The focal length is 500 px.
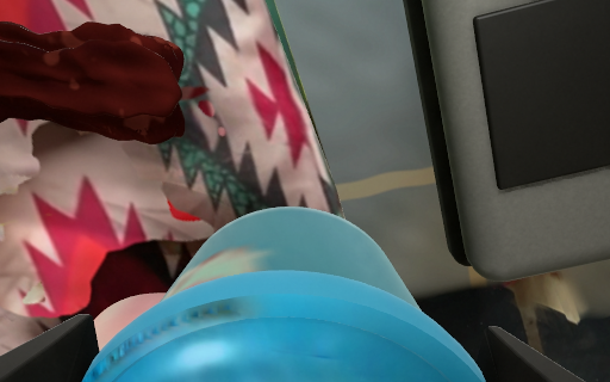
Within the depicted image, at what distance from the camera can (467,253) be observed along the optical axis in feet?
2.15

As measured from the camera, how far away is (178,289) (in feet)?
0.42

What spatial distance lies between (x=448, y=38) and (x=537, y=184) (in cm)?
20.1

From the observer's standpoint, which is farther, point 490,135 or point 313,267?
point 490,135

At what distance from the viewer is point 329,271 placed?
0.12m

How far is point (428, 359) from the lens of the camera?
101 millimetres

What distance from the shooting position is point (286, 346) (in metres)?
0.10

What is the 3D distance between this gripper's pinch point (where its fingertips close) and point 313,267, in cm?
1.8

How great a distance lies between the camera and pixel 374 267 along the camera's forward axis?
0.451 feet

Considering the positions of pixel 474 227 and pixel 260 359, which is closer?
pixel 260 359

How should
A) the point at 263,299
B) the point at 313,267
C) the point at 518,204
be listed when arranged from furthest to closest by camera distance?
1. the point at 518,204
2. the point at 313,267
3. the point at 263,299

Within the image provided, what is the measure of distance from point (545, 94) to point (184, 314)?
55.4 cm

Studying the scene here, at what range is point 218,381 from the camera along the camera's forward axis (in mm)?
104

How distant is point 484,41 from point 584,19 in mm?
106

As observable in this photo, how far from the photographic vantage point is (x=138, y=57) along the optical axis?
208 mm

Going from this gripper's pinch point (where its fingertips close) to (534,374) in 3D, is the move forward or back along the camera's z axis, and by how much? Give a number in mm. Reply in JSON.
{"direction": "back", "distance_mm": 25}

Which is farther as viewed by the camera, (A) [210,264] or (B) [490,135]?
(B) [490,135]

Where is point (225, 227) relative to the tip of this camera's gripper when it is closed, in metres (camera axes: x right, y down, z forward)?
(-0.024, -0.021, 0.061)

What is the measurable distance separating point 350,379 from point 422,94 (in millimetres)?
613

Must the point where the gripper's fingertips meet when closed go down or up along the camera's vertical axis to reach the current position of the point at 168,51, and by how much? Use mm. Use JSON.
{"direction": "up", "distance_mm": 95}

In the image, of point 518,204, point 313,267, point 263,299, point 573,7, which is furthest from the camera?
point 518,204

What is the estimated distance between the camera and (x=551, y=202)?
1.943 feet

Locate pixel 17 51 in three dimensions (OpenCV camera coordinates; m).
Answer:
(-0.119, -0.057, 0.204)

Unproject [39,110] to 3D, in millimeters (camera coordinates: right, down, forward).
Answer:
(-118, -36, 220)

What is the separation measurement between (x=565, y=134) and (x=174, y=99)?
1.624ft

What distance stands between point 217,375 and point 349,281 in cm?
3.4

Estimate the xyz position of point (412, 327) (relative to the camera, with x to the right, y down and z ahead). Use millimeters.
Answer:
(22, 27, 99)
